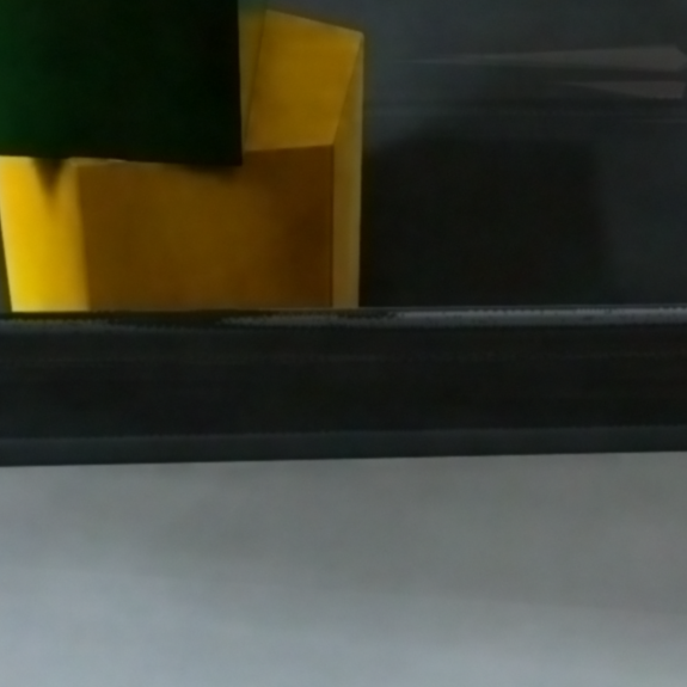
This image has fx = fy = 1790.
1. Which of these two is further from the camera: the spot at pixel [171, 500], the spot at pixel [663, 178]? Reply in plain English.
The spot at pixel [663, 178], it's more distant.
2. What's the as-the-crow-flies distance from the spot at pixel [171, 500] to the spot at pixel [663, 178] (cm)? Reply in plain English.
Estimated: 16.0 cm.
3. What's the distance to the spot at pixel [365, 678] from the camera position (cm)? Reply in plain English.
The depth is 9.0 cm.
